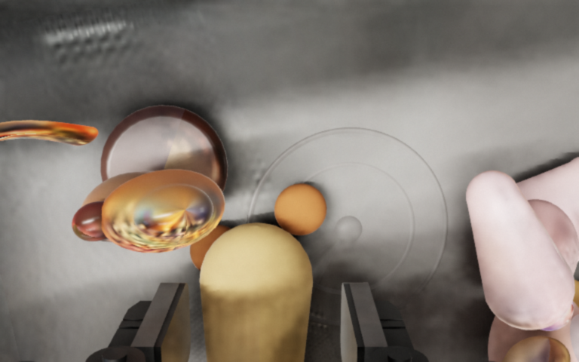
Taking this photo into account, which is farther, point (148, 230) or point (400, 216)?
point (400, 216)

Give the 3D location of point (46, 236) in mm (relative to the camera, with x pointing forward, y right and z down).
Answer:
(197, -69, 16)

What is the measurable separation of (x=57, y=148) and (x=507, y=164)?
0.426 ft

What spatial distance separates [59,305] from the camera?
0.658 ft

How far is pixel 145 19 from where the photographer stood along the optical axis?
189mm

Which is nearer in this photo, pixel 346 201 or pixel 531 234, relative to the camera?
pixel 531 234

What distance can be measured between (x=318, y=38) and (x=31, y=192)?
3.60 inches

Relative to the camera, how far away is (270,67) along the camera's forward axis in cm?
19.5

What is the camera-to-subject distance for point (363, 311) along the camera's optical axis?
0.166 metres

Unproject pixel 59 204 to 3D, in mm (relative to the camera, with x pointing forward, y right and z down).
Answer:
(196, -65, 7)

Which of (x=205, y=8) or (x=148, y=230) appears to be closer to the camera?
(x=148, y=230)

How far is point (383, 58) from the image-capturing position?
7.79 inches

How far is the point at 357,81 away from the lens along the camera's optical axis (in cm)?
19.8

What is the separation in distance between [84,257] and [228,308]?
1.95 inches

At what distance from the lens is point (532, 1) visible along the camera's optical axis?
199mm

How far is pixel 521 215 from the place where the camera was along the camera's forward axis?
6.41 inches

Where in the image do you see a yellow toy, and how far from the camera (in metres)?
(259, 297), 0.174 metres

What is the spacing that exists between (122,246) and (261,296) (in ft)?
0.146
